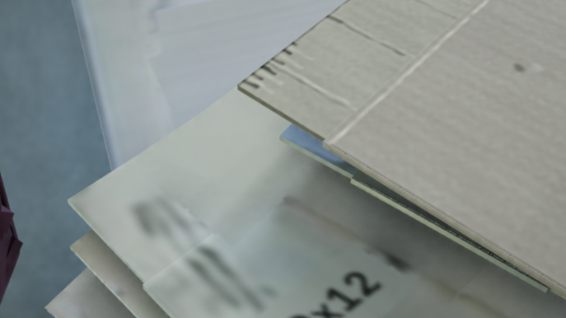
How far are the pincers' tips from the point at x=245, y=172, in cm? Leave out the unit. 24.9
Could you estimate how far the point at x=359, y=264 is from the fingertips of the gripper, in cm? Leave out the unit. 22.0
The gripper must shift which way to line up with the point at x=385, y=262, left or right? right
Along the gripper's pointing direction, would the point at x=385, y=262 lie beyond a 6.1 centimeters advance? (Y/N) Y
